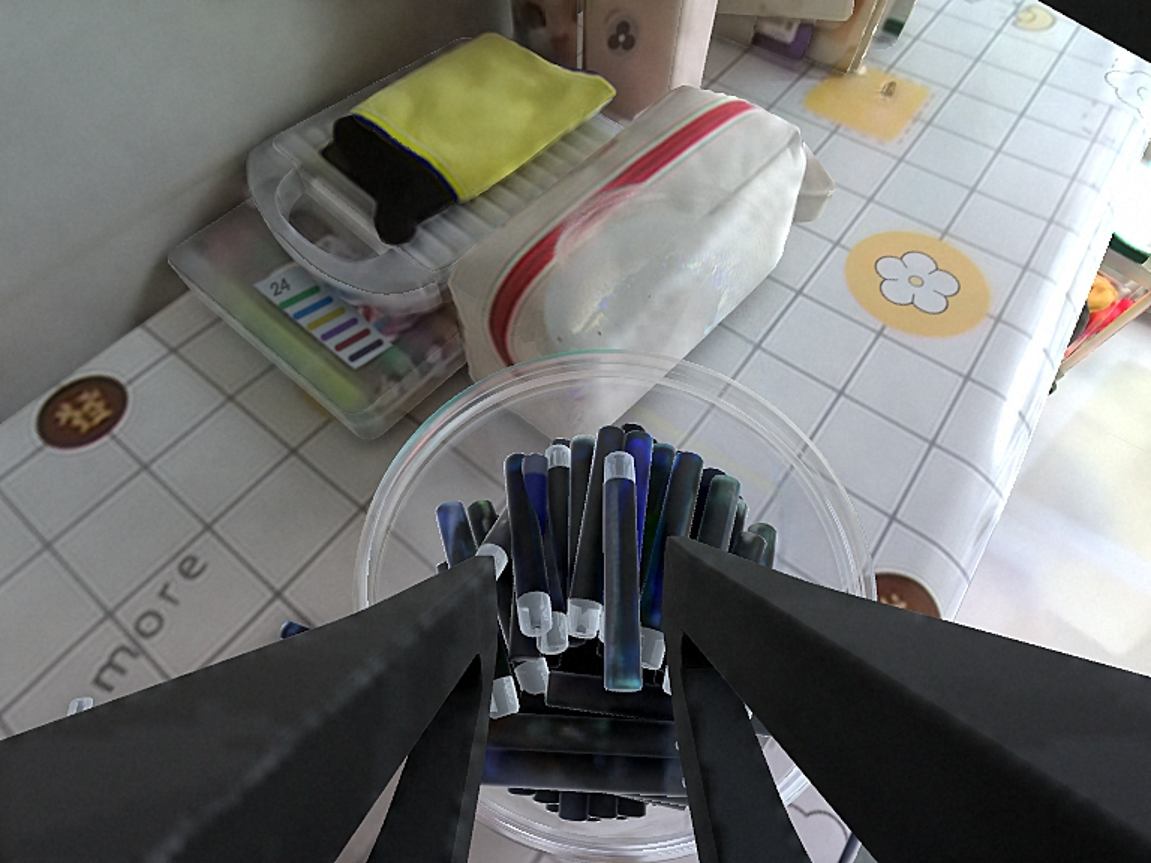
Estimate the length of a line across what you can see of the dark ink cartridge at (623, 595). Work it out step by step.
Physical size: about 5.1 cm
Endpoints: (623, 452), (623, 691)
Size in pixels = 691 - 452 = 239 px
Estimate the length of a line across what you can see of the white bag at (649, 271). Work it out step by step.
Physical size: about 10.5 cm
Endpoints: (570, 171), (702, 339)
Size in pixels = sqrt((702 - 570)^2 + (339 - 171)^2) = 214 px
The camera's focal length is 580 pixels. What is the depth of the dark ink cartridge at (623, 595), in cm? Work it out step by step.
Depth = focal length * physical size / size in pixels = 580 * 5.1 / 239 = 12.4 cm
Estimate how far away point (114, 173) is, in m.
0.272
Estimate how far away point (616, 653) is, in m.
0.114
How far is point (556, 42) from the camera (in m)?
0.383
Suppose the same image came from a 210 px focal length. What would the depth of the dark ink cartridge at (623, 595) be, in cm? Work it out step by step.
Depth = focal length * physical size / size in pixels = 210 * 5.1 / 239 = 4.5 cm
